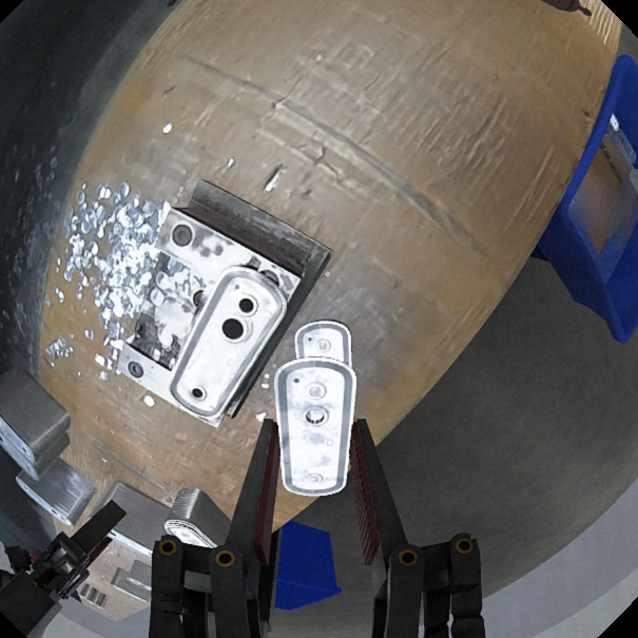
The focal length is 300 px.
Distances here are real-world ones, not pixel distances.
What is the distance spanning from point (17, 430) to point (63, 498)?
5.27 inches

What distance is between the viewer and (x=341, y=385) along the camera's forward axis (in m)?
0.133

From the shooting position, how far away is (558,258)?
464 mm

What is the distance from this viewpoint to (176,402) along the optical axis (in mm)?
162

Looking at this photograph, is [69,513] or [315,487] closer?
[315,487]

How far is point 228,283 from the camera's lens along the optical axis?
0.458 feet

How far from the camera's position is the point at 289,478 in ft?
0.511

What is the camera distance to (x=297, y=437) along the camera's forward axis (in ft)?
0.473

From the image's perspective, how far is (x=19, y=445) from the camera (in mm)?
165

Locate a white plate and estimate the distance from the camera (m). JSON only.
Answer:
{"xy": [293, 385], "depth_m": 0.133}

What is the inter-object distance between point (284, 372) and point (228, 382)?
49 mm

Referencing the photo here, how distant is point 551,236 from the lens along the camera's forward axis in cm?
41.7

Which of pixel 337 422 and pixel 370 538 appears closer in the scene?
pixel 370 538

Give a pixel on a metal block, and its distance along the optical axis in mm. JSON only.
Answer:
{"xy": [209, 320], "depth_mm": 148}

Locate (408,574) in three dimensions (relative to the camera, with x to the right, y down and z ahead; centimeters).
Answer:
(2.7, 7.5, 6.1)

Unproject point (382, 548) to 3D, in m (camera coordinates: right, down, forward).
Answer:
(0.021, 0.075, 0.075)

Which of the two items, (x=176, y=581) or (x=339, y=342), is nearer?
(x=176, y=581)

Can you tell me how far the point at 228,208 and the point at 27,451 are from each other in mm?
304

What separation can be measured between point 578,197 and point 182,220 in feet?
2.246
